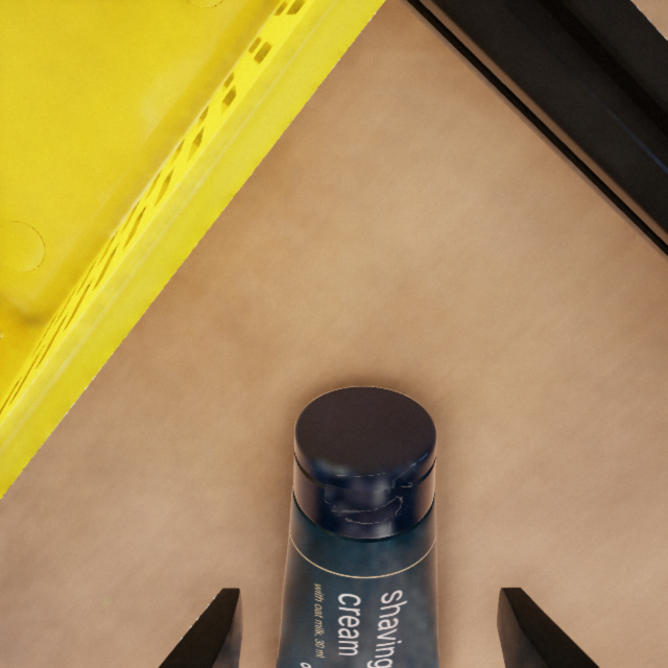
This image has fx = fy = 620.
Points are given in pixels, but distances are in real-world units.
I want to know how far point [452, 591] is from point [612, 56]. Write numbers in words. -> one hundred twenty-five millimetres
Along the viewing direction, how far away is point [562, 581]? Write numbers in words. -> one hundred fifty-eight millimetres
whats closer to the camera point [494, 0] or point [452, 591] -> point [494, 0]
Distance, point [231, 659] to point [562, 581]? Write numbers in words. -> eighty-six millimetres
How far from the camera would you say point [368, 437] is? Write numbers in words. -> one hundred seventeen millimetres
